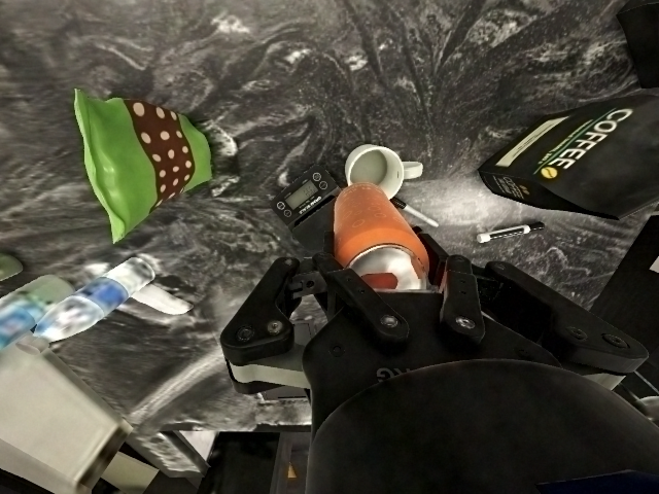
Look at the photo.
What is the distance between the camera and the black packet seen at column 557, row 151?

The camera is 27.5 cm from the black packet seen at column 557, row 151.

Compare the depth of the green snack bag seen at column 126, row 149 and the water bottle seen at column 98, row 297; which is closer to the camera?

the green snack bag

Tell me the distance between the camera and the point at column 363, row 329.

7.7 cm or so.

